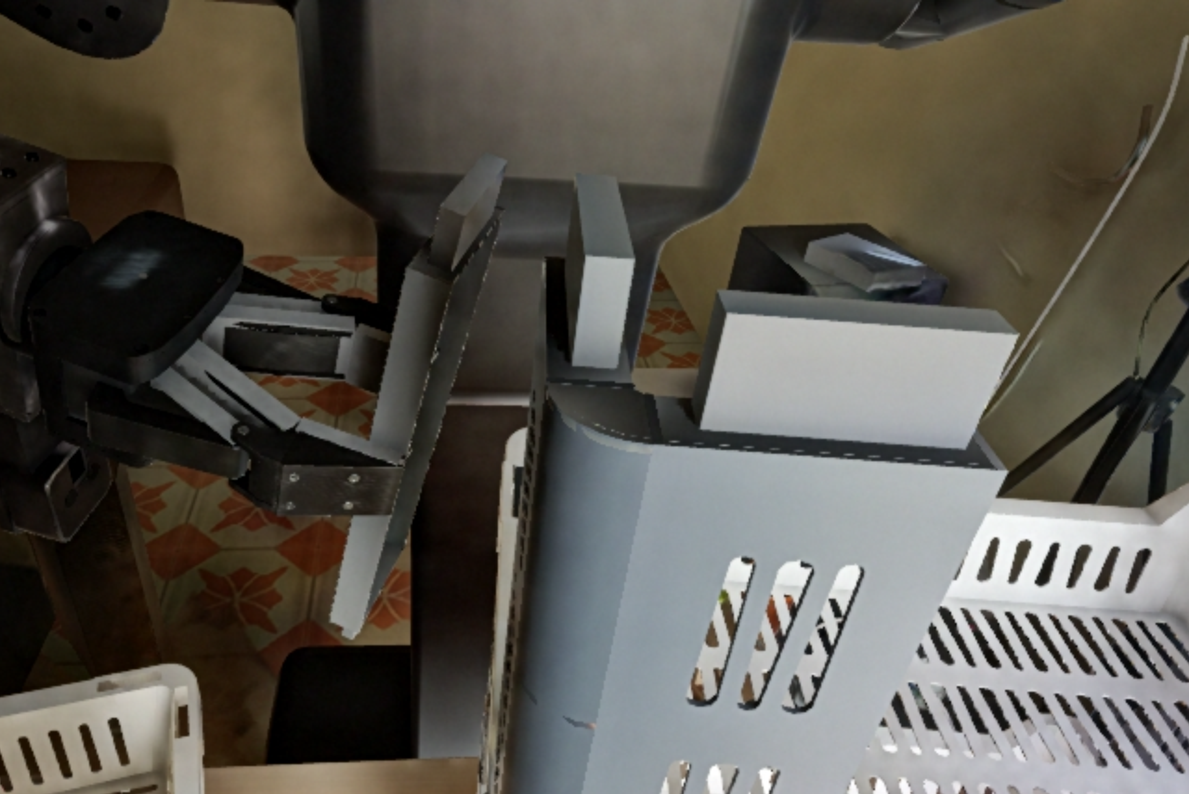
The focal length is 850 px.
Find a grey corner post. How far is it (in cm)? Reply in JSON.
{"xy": [859, 426], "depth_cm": 12.3}
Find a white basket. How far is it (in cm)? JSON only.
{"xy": [179, 783], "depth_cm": 51.8}
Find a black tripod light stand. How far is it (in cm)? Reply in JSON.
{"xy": [1150, 400], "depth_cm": 88.6}
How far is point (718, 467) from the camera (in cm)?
12.2
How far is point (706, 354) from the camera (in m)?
0.123
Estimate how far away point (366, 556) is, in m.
0.332
